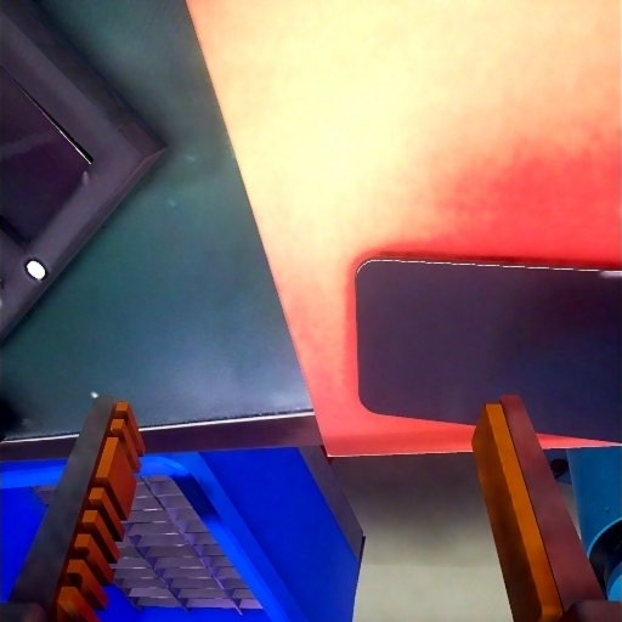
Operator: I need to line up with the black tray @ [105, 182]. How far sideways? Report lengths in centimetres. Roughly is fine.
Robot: Left: 10 centimetres.
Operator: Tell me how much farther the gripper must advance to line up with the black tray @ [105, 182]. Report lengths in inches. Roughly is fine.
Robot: 7 inches.
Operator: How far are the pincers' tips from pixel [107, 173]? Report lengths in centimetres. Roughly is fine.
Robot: 22 centimetres.
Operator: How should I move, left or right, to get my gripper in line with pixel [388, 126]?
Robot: Right.
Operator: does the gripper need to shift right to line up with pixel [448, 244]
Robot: Yes.
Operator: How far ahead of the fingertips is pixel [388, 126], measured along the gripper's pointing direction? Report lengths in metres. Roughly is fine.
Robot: 0.13 metres.
